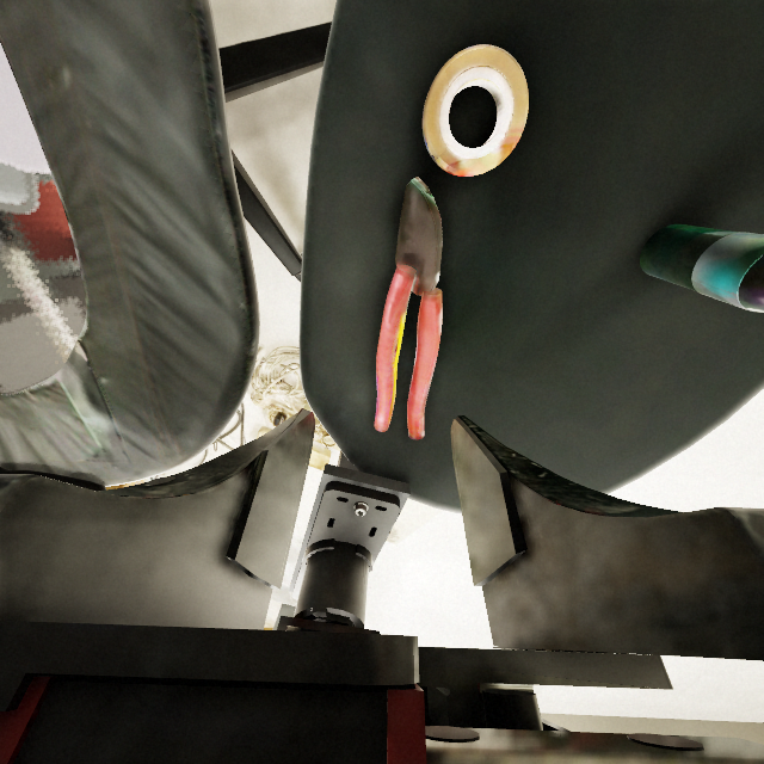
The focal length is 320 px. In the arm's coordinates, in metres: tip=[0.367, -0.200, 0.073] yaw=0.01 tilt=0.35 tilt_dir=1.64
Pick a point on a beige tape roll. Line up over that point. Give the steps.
Beige tape roll: pixel (460, 75)
Spot straight below the gripper: (387, 336)
Offset right in the picture ≈ 0.029 m
Offset up in the picture ≈ 0.131 m
Picture right, in the arm's axes = (cos(yaw), sin(yaw)) = (cos(0.01), sin(0.01)) = (1.000, 0.010)
Picture up, in the arm's axes = (-sin(yaw), cos(yaw)) = (-0.010, 1.000)
Move = offset right × picture right + offset up × picture up = 0.029 × (1.000, 0.010) + 0.131 × (-0.010, 1.000) = (0.028, 0.131) m
Target = tip + move = (0.367, -0.200) + (0.028, 0.131) = (0.395, -0.069) m
Distance to move = √(0.028² + 0.131²) = 0.134 m
Lined up to begin with (within 0.02 m)? 0.134 ≥ 0.02, so no
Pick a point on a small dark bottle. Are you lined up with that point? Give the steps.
Small dark bottle: pixel (720, 253)
Spot straight below the gripper: (387, 336)
Offset right in the picture ≈ 0.156 m
Offset up in the picture ≈ 0.061 m
Picture right, in the arm's axes = (cos(yaw), sin(yaw)) = (cos(0.01), sin(0.01)) = (1.000, 0.010)
Picture up, in the arm's axes = (-sin(yaw), cos(yaw)) = (-0.010, 1.000)
Move = offset right × picture right + offset up × picture up = 0.156 × (1.000, 0.010) + 0.061 × (-0.010, 1.000) = (0.155, 0.063) m
Target = tip + move = (0.367, -0.200) + (0.155, 0.063) = (0.522, -0.137) m
Distance to move = √(0.155² + 0.063²) = 0.167 m
Lined up (within 0.02 m)? 0.167 ≥ 0.02, so no
